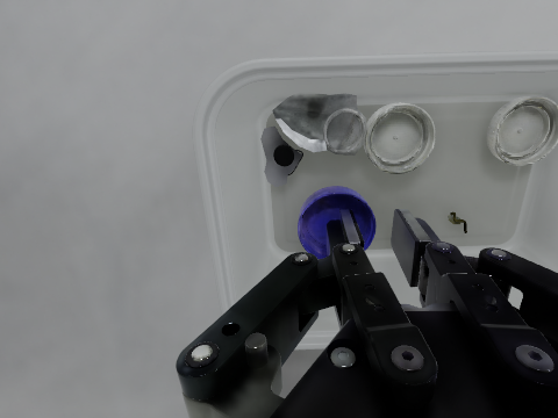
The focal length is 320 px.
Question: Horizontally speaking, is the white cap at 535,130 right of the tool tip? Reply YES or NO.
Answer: YES.

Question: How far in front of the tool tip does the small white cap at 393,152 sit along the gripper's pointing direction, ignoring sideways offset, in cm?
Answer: Around 0.7 cm.

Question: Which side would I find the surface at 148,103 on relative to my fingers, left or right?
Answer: Left.

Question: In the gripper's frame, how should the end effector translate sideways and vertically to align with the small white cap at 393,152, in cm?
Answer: 0.9 cm to the right, then 3.7 cm up.

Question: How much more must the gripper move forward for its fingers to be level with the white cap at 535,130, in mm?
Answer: Around 9 mm.

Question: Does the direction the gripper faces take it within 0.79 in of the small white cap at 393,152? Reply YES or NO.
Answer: NO.

